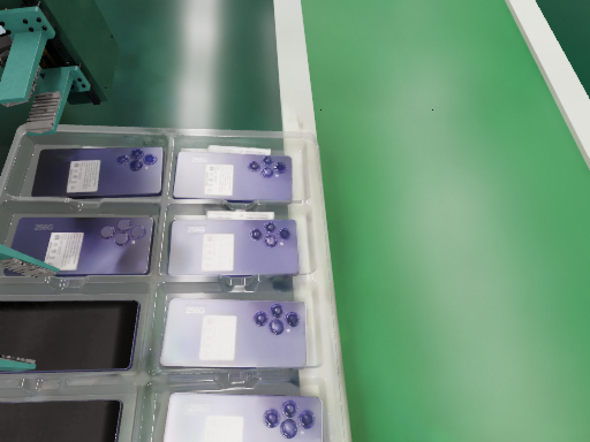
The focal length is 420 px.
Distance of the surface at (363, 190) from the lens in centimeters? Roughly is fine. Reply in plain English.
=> I'd say 63 cm.
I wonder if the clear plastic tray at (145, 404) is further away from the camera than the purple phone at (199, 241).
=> no
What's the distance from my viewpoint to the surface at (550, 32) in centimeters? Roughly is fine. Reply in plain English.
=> Estimated at 86 cm.
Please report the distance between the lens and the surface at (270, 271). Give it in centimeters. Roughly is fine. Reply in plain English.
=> I'd say 52 cm.
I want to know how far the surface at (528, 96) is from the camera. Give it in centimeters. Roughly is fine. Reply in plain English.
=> Estimated at 77 cm.
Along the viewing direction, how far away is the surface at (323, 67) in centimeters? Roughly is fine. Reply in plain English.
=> It's about 75 cm away.
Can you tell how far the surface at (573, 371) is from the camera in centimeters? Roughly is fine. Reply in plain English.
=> It's roughly 53 cm from the lens.
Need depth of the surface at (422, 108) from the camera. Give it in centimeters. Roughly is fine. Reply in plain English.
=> 72 cm.
